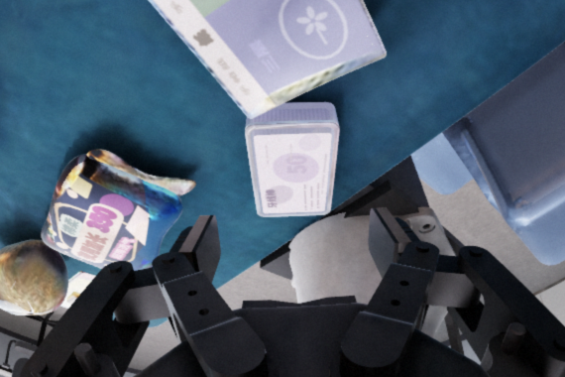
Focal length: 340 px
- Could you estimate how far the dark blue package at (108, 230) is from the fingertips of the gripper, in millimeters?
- Roughly 178 mm.
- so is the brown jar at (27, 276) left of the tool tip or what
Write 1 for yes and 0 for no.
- 1
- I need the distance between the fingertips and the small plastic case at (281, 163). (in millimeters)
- Roughly 76 mm.
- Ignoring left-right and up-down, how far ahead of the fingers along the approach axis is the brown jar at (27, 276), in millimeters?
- Roughly 98 mm.
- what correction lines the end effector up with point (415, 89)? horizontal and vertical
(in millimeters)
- 82 mm right; 63 mm up.
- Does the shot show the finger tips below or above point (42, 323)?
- Above.
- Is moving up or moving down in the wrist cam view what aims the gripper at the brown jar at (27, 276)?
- Down.
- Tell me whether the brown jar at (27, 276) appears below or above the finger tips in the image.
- Below.
